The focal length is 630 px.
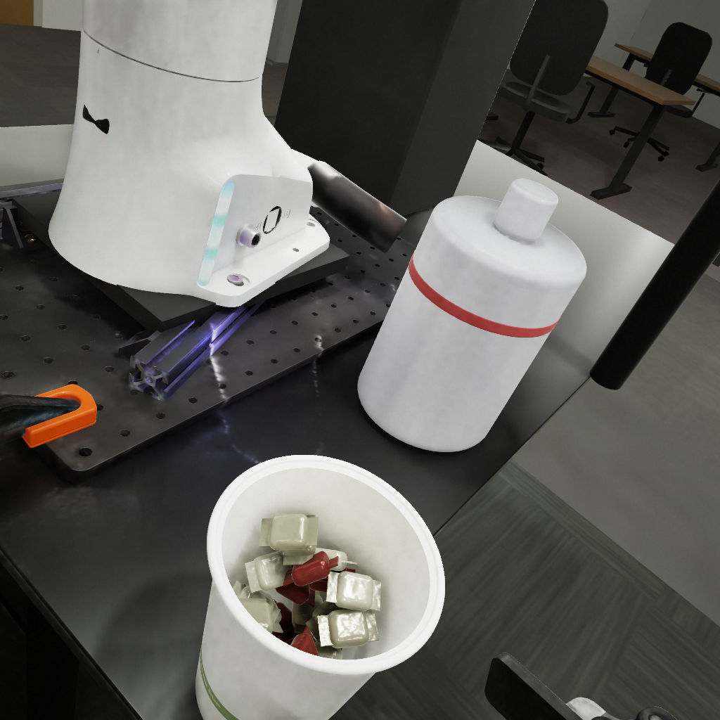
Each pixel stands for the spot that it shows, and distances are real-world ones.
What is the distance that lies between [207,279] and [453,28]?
1.265 ft

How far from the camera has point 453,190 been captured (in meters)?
0.86

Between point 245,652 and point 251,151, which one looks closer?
point 245,652

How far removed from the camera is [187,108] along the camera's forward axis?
0.37 meters

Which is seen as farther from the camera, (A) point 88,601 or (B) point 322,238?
(B) point 322,238

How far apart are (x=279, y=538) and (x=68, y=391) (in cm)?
18.3

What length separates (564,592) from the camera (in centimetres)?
156.3

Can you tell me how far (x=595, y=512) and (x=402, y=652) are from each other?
1.79m

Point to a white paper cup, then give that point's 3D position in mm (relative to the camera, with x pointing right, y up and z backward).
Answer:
(347, 600), at (-5, -97, -254)

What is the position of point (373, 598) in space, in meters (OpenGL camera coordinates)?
(0.006, -0.100, -0.263)

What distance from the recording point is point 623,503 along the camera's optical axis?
6.236 feet

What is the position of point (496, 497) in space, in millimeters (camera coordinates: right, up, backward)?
(380, -384, -1753)

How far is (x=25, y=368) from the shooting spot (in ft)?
1.26

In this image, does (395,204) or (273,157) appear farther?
(395,204)

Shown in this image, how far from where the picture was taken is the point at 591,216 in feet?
3.39

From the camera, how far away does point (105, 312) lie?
1.467ft

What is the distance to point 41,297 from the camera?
43.9 cm

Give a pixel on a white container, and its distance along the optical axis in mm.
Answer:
[469, 354], 405 mm

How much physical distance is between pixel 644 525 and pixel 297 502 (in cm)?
185.0
